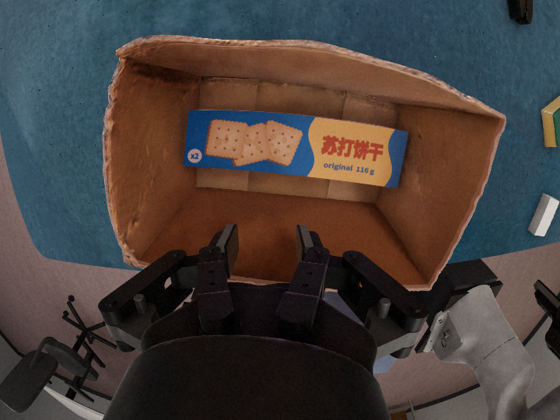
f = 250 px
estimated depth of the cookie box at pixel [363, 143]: 22.6 cm
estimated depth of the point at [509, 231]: 34.4 cm
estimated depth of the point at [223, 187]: 29.6 cm
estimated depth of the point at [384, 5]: 20.3 cm
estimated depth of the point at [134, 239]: 16.4 cm
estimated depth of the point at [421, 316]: 7.9 cm
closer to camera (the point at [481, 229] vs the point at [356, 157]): the point at [356, 157]
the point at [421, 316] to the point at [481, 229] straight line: 39.6 cm
